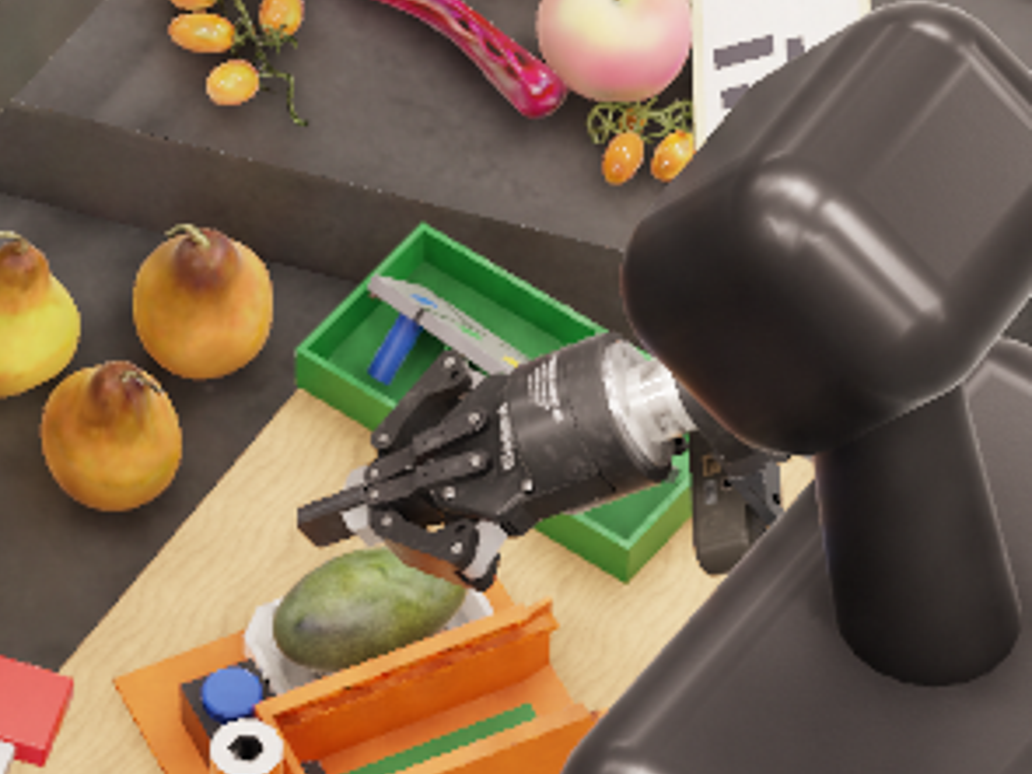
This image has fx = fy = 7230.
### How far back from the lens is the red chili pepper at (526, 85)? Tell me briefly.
About 3.95 m from the camera.

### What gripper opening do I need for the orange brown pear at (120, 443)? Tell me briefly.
Around 0.07 m across.

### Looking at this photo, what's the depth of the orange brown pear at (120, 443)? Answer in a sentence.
The depth is 3.76 m.

